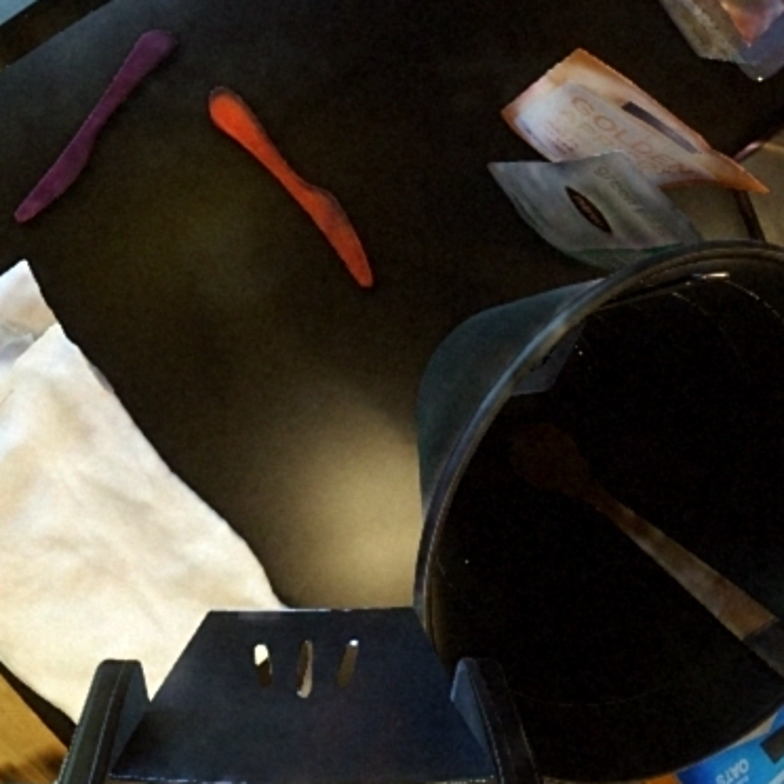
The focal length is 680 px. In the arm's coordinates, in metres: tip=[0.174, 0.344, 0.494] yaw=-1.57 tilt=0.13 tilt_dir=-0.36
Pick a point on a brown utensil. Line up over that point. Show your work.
Brown utensil: at (544, 458)
Where the gripper would land: (272, 336)
Gap right in the image ~ 0.204 m
Gap up in the image ~ -0.086 m
Image right, in the arm's axes = (cos(yaw), sin(yaw)) = (cos(-1.57), sin(-1.57)) = (0.001, -1.000)
Image up, in the arm's axes = (-sin(yaw), cos(yaw)) = (1.000, 0.001)
Move = gap right * image right + gap up * image up = 0.204 * (0.001, -1.000) + (-0.086) * (1.000, 0.001) = (-0.086, -0.204) m
Target = tip + move = (0.174, 0.344) + (-0.086, -0.204) = (0.088, 0.140) m
Length of the move = sqrt((-0.086)**2 + (-0.204)**2) = 0.221 m
Lined up before the move (within 0.02 m)? 0.221 >= 0.02, so no
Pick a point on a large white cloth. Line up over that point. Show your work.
Large white cloth: at (108, 525)
Where the gripper would land: (272, 336)
Gap right in the image ~ -0.131 m
Gap up in the image ~ -0.143 m
Image right, in the arm's axes = (cos(yaw), sin(yaw)) = (cos(-1.57), sin(-1.57)) = (0.001, -1.000)
Image up, in the arm's axes = (-sin(yaw), cos(yaw)) = (1.000, 0.001)
Move = gap right * image right + gap up * image up = -0.131 * (0.001, -1.000) + (-0.143) * (1.000, 0.001) = (-0.143, 0.131) m
Target = tip + move = (0.174, 0.344) + (-0.143, 0.131) = (0.031, 0.475) m
Length of the move = sqrt((-0.143)**2 + 0.131**2) = 0.194 m
Lined up before the move (within 0.02 m)? 0.194 >= 0.02, so no
